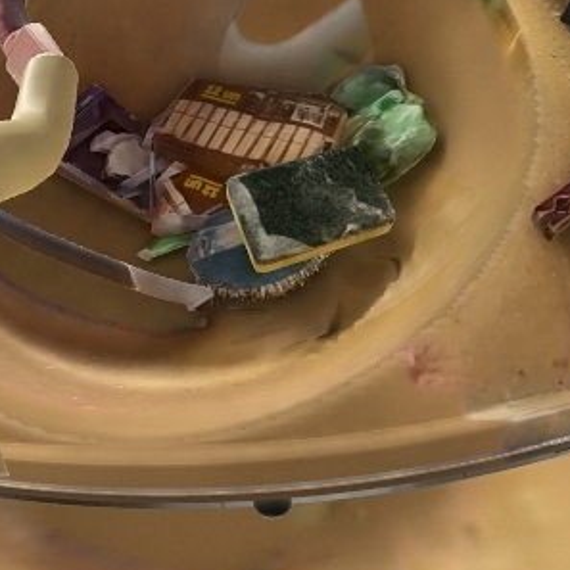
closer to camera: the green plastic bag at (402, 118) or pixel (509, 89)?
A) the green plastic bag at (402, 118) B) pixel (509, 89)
B
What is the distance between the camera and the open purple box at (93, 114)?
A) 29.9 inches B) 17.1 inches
B
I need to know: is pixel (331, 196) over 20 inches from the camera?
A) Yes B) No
B
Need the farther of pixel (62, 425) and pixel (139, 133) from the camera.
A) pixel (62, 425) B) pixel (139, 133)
B
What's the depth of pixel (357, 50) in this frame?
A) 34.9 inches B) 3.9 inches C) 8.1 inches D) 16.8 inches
D
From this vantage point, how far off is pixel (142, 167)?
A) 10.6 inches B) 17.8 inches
B
